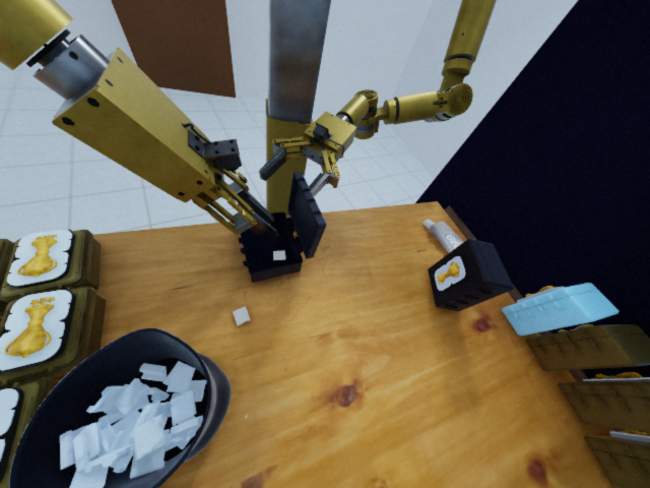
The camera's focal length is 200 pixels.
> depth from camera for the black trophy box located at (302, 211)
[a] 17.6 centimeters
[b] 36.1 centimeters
b
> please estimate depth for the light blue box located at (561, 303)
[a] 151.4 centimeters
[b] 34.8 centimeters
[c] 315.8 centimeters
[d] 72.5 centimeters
b
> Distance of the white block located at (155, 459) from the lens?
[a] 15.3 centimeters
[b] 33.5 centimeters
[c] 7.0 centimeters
a
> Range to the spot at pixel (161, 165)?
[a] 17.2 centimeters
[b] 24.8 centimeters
a
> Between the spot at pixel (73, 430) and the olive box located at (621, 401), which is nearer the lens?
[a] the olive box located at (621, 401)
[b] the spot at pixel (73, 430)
b
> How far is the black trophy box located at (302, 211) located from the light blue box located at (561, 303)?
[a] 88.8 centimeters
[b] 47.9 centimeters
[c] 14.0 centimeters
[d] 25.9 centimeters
b
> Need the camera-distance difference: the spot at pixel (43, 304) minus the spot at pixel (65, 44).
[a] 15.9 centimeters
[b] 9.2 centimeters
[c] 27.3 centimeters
b
